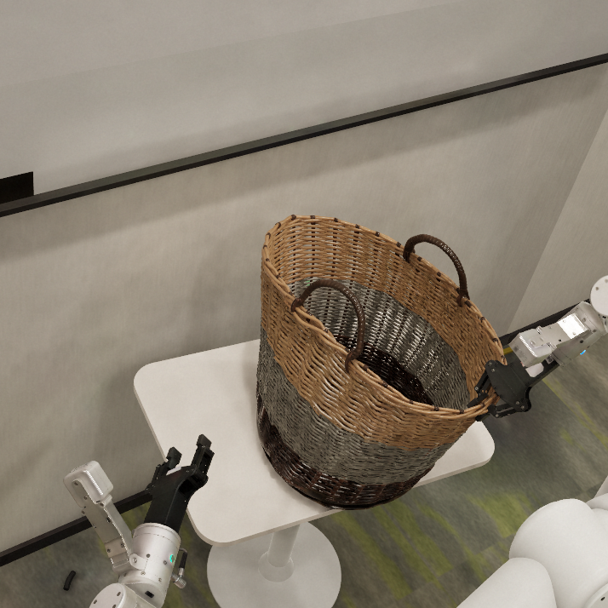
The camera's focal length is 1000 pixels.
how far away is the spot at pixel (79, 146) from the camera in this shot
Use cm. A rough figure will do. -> 149cm
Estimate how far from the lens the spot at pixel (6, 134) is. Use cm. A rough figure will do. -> 140cm
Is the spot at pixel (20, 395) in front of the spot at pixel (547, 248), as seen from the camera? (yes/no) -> yes
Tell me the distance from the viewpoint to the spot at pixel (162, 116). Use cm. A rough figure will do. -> 154cm
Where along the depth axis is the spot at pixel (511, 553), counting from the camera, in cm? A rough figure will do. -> 93cm
